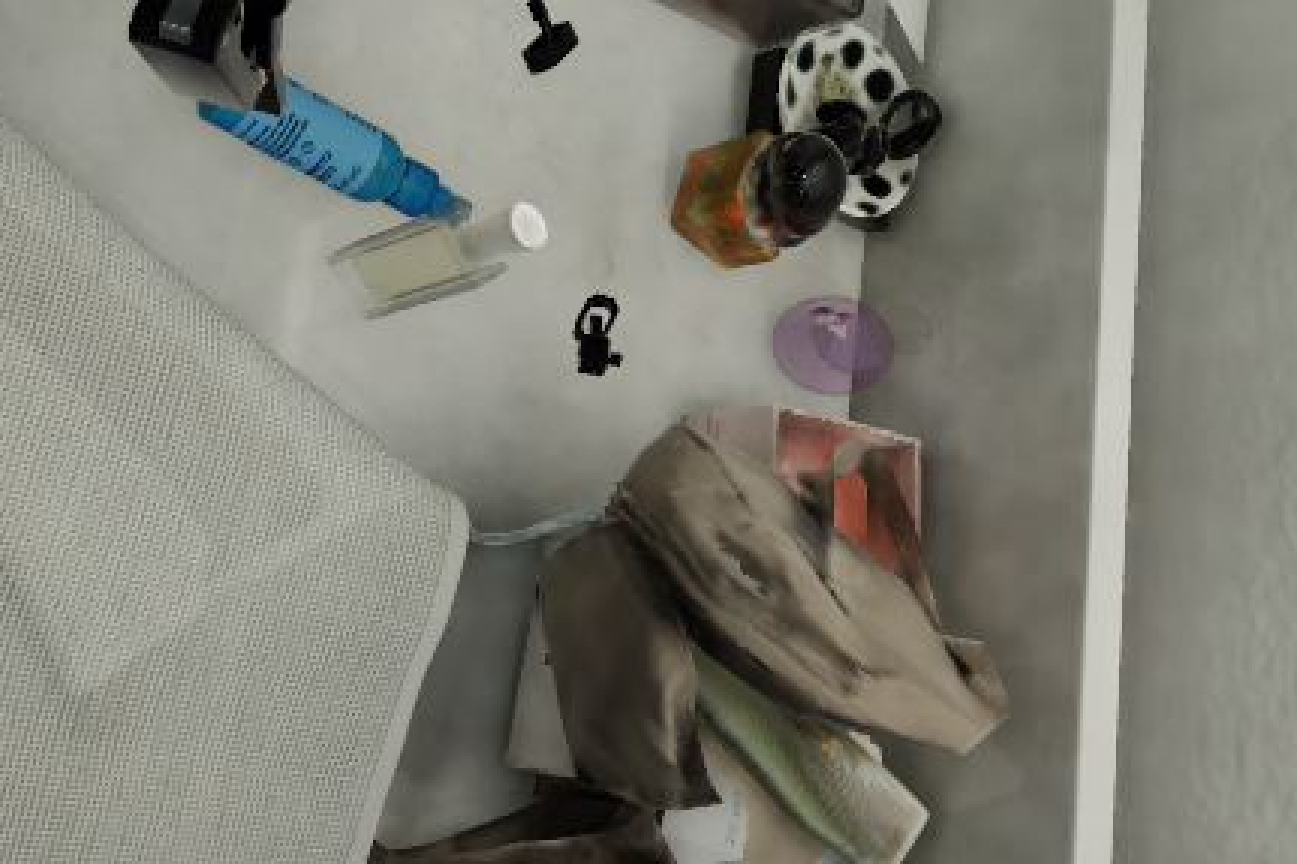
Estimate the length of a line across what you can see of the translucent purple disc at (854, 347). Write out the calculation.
Actual span ≈ 4.4 cm
Endpoints: (849, 394), (860, 304)
Apparent span = √((860 - 849)² + (394 - 304)²) = 91 px
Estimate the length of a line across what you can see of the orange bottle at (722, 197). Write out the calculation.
Actual span ≈ 6.2 cm
Endpoints: (720, 141), (726, 267)
Apparent span = √((726 - 720)² + (267 - 141)²) = 126 px
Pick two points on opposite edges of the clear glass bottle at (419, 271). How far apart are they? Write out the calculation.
Actual span ≈ 3.4 cm
Endpoints: (402, 223), (430, 300)
Apparent span = √((430 - 402)² + (300 - 223)²) = 82 px
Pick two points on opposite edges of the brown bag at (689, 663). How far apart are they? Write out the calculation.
Actual span ≈ 14.6 cm
Endpoints: (689, 428), (689, 809)
Apparent span = 809 - 428 = 381 px
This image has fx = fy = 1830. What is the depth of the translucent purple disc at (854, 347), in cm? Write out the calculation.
Depth = focal length × actual span / apparent span = 1830 × 4.4 / 91 = 88.5 cm
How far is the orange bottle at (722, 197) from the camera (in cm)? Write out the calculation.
Depth = focal length × actual span / apparent span = 1830 × 6.2 / 126 = 90.0 cm
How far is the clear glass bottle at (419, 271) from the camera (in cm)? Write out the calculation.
Depth = focal length × actual span / apparent span = 1830 × 3.4 / 82 = 75.9 cm
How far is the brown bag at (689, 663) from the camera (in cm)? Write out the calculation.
Depth = focal length × actual span / apparent span = 1830 × 14.6 / 381 = 70.1 cm
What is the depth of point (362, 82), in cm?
78.6
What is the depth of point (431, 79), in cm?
80.9
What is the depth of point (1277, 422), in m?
0.758
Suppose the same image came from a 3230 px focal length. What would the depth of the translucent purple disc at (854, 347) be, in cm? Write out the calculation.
Depth = focal length × actual span / apparent span = 3230 × 4.4 / 91 = 156.2 cm
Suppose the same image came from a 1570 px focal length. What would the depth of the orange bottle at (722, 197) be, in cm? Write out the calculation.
Depth = focal length × actual span / apparent span = 1570 × 6.2 / 126 = 77.3 cm
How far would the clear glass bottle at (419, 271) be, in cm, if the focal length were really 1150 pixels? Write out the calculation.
Depth = focal length × actual span / apparent span = 1150 × 3.4 / 82 = 47.7 cm
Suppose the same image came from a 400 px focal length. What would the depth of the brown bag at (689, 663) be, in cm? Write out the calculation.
Depth = focal length × actual span / apparent span = 400 × 14.6 / 381 = 15.3 cm
